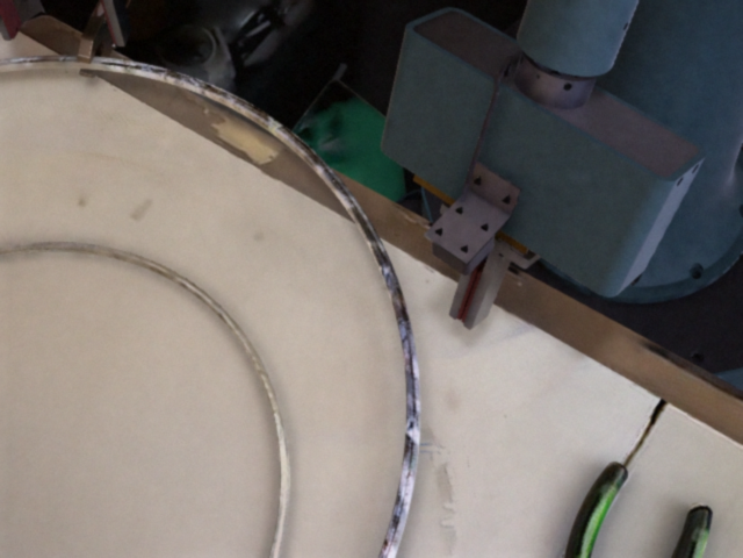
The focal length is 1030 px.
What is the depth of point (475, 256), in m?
0.502
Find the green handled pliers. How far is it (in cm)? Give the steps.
Position in the image: (599, 495)
Edges: (580, 505), (605, 517)
Apparent size = √((605 - 580)² + (517 - 505)²) = 28 px
Actual size ≈ 1.5 cm
Distance from the camera = focal length × actual size / apparent size = 1030 × 1.5 / 28 = 55.2 cm
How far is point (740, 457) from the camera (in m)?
0.580
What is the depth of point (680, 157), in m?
0.468
